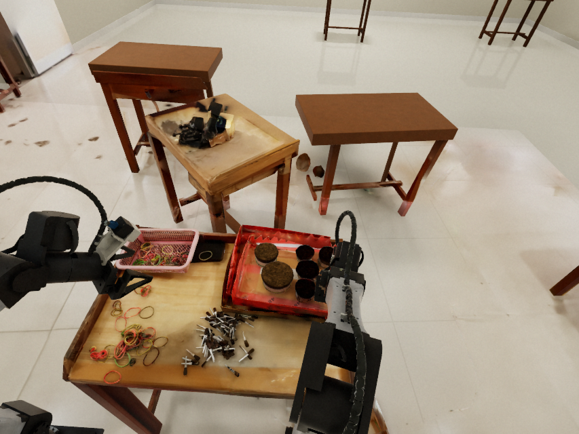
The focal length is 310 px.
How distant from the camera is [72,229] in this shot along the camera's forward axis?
52.4 cm

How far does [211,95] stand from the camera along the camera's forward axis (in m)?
2.267

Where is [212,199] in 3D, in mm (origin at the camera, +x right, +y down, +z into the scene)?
(-346, -77, 1353)

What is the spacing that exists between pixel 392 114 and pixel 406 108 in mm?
138

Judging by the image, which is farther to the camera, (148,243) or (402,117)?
(402,117)

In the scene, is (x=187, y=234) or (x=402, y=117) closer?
(x=187, y=234)

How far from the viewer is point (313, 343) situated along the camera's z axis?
37.9cm

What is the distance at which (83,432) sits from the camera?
0.644 meters

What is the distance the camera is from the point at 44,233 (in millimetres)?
493

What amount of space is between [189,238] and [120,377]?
439 mm

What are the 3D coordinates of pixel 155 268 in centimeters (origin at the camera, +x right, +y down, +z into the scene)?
(-40.1, 15.4, 90.4)

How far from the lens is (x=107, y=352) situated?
77.3 centimetres

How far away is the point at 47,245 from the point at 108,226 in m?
0.097

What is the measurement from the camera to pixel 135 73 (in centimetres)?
193.0

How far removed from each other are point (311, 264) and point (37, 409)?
682mm

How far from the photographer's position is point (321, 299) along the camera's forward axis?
0.751 meters

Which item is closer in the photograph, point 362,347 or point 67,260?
point 362,347

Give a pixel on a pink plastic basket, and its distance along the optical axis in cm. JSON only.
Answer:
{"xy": [139, 268], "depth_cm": 90.7}

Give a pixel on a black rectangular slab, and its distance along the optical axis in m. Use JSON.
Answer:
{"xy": [214, 246], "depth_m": 1.043}
